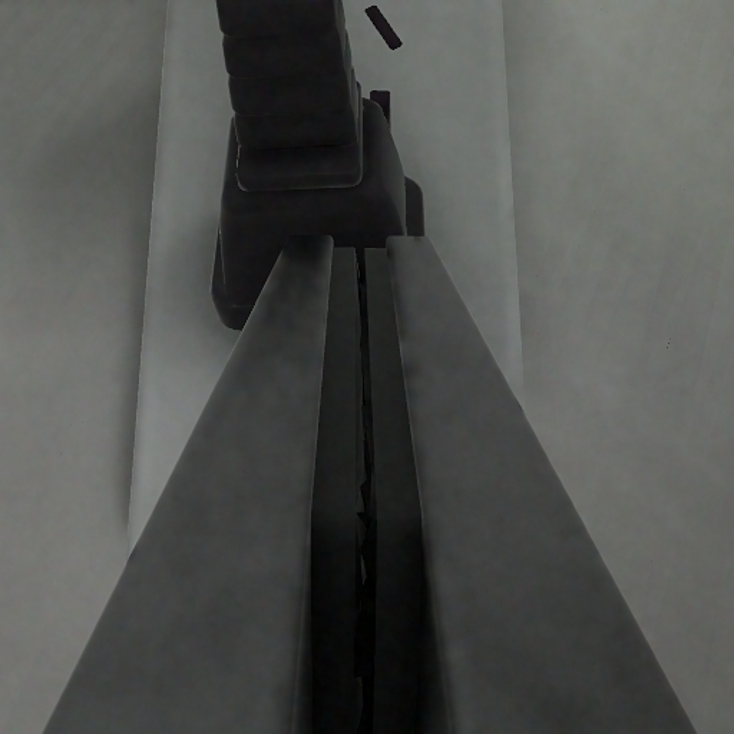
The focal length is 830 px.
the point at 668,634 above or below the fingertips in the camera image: Below.
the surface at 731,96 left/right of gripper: Right.
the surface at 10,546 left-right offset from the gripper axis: Left by 5.3 centimetres.
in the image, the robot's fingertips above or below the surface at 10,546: Above.
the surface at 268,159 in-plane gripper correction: Left by 0.9 centimetres, then up by 1.8 centimetres.
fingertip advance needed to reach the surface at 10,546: 3.3 centimetres.
